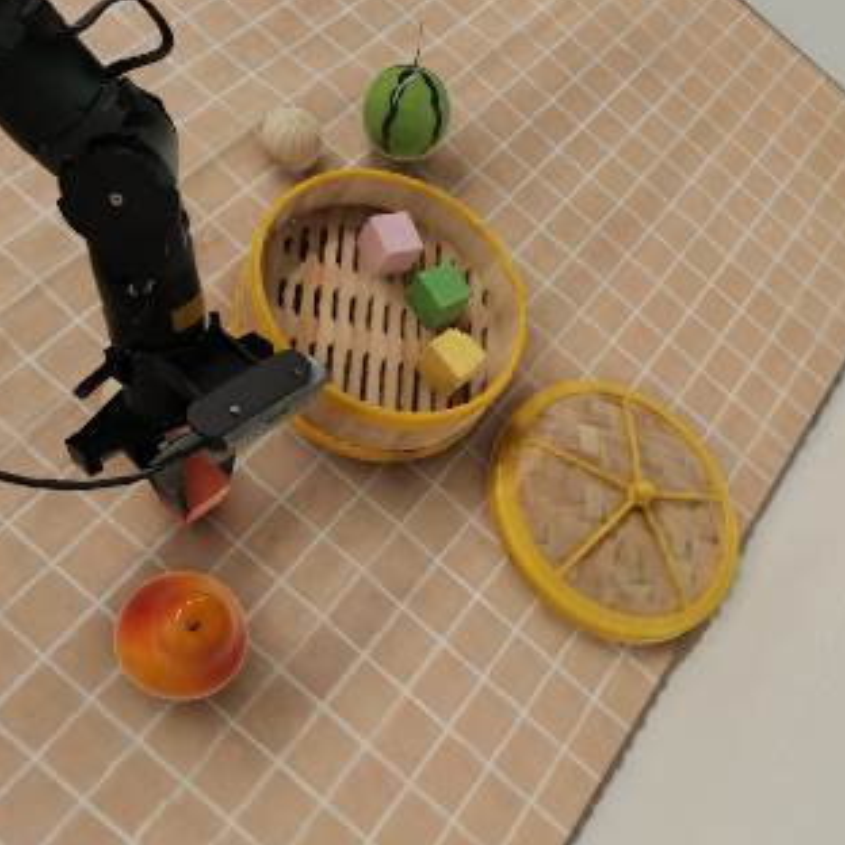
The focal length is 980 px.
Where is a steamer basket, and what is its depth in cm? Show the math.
Location: (342, 410)
Edge pixels: (249, 251), (509, 381)
Size in pixels = sqrt((509 - 249)^2 + (381 - 251)^2) = 291 px
Physical size: about 21.2 cm
Depth = focal length * physical size / size in pixels = 980 * 21.2 / 291 = 71.4 cm
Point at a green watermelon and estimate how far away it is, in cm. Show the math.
Location: (410, 101)
Edge pixels: (382, 73), (430, 151)
Size in pixels = sqrt((430 - 382)^2 + (151 - 73)^2) = 92 px
Physical size: about 7.4 cm
Depth = focal length * physical size / size in pixels = 980 * 7.4 / 92 = 78.8 cm
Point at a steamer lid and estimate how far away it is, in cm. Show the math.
Location: (591, 532)
Edge pixels: (513, 414), (712, 613)
Size in pixels = sqrt((712 - 513)^2 + (613 - 414)^2) = 281 px
Physical size: about 22.2 cm
Depth = focal length * physical size / size in pixels = 980 * 22.2 / 281 = 77.4 cm
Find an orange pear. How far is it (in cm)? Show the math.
Location: (166, 618)
Edge pixels: (114, 635), (249, 635)
Size in pixels = 249 - 114 = 135 px
Physical size: about 8.0 cm
Depth = focal length * physical size / size in pixels = 980 * 8.0 / 135 = 58.1 cm
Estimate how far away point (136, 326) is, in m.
0.50
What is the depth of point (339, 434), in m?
0.72
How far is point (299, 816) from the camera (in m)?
0.63
